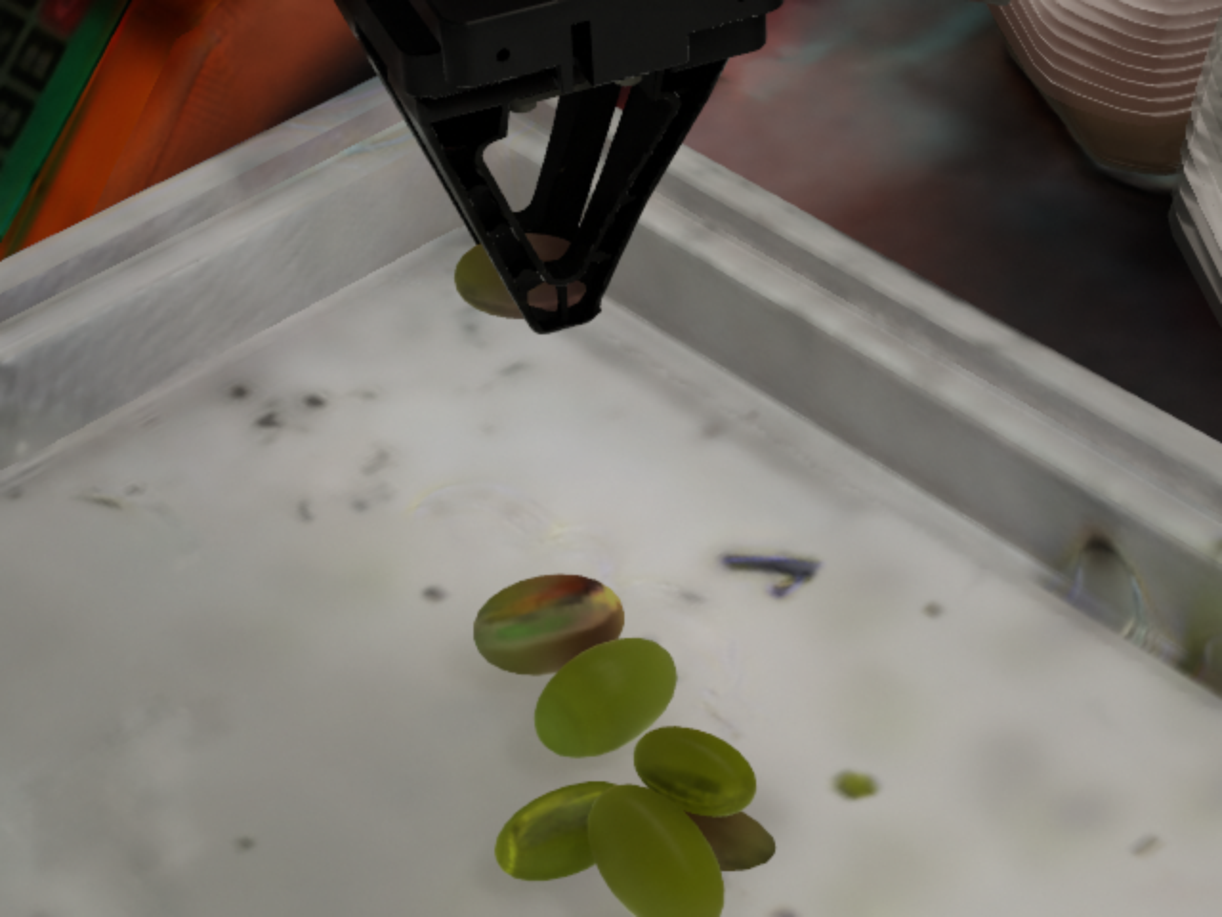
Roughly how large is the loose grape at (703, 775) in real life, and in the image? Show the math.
Physical span: about 2.5 cm
Edges: (637, 742), (752, 799)
Span in pixels = sqrt((752 - 637)^2 + (799 - 742)^2) = 128 px
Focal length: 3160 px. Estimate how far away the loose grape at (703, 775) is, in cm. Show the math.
Distance from the camera = focal length * physical span / span in pixels = 3160 * 2.5 / 128 = 61.7 cm
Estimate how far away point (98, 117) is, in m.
0.741
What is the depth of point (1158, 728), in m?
0.628
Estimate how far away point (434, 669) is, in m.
0.650
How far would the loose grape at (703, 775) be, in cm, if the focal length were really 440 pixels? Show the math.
Distance from the camera = focal length * physical span / span in pixels = 440 * 2.5 / 128 = 8.6 cm
